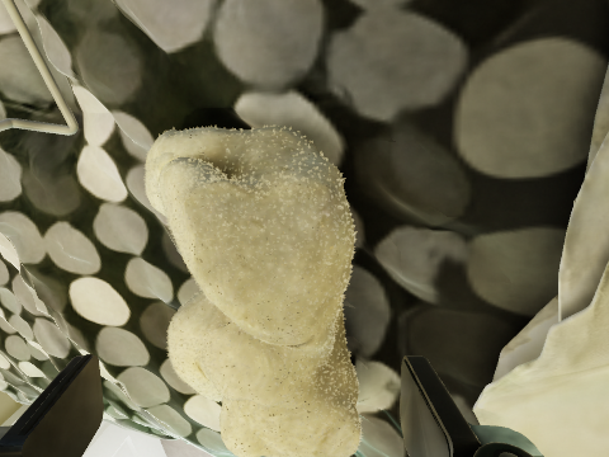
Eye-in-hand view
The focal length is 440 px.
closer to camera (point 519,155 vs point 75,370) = point 75,370
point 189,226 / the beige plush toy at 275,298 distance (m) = 0.044
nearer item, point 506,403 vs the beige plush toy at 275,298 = beige plush toy at 275,298
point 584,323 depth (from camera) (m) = 0.160
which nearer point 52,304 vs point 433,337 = point 433,337
